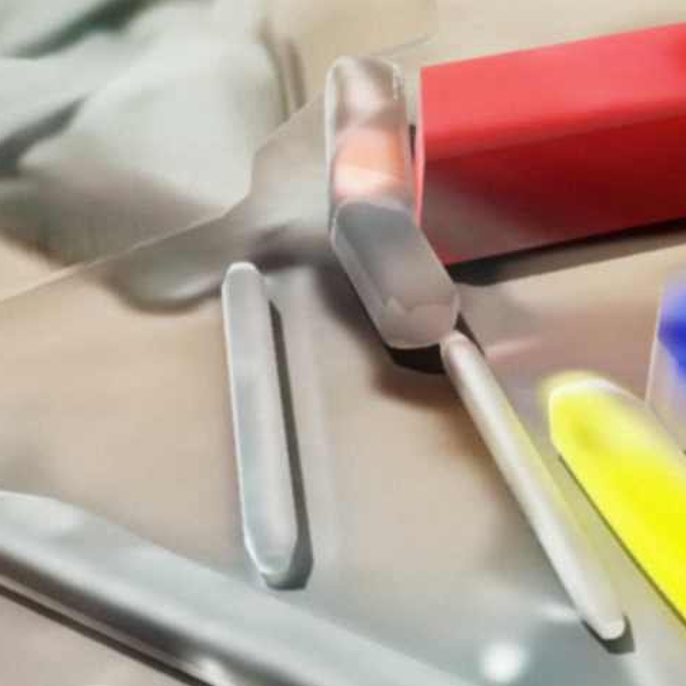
Q: How far back from the lens is the slim grey rod at column 247, row 327 (cm)?
A: 34.7 cm.
Q: how far apart the orange grey screwdriver at column 368, row 253 and the slim grey rod at column 247, row 327
In cm, please.
A: 2.6 cm.
Q: Which is at less depth: the surface at column 560, row 539 or the orange grey screwdriver at column 368, row 253?
A: The surface at column 560, row 539.
Q: What is the distance between the surface at column 659, row 385 and the surface at column 432, row 675, measured point to point (cm)?
A: 7.4 cm.
Q: In terms of distance to the camera, which is greater: the surface at column 432, row 675 or the surface at column 483, row 436?
A: The surface at column 483, row 436.
Q: How far would I have to move to get from the surface at column 229, row 130 to the surface at column 616, row 87 in a straight line (cm)?
A: 7.5 cm.
Q: Report the depth value at the surface at column 229, row 130. In cm, please.
A: 37.6 cm.
